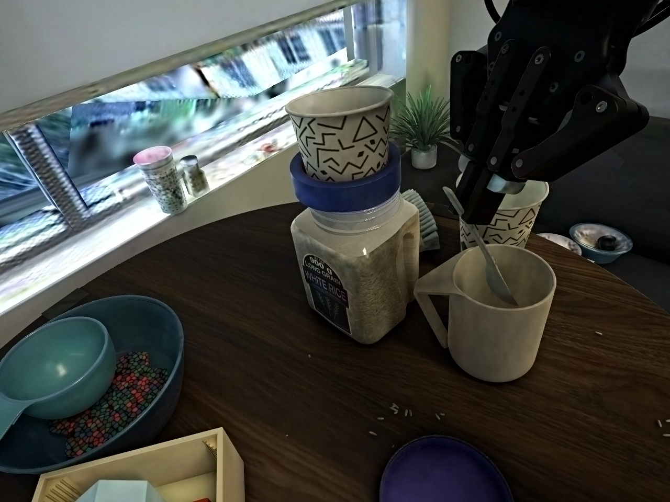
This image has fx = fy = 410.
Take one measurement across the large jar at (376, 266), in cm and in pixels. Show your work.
True span ~ 12.3 cm
Opposite edges: (303, 284), (418, 256)
Span in pixels = sqrt((418 - 303)**2 + (284 - 256)**2) = 118 px
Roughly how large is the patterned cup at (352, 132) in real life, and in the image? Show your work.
True span ~ 7.4 cm
Opposite edges: (297, 140), (389, 127)
Span in pixels = sqrt((389 - 297)**2 + (140 - 127)**2) = 93 px
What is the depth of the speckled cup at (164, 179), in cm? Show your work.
True span ~ 7.7 cm
Opposite edges: (149, 188), (177, 172)
Span in pixels = sqrt((177 - 149)**2 + (188 - 172)**2) = 32 px
Distance = focal length * true span / span in pixels = 410 * 7.7 / 32 = 98.7 cm
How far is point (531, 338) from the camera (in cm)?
32.7
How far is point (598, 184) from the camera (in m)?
1.407
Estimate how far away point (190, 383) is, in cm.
40.8
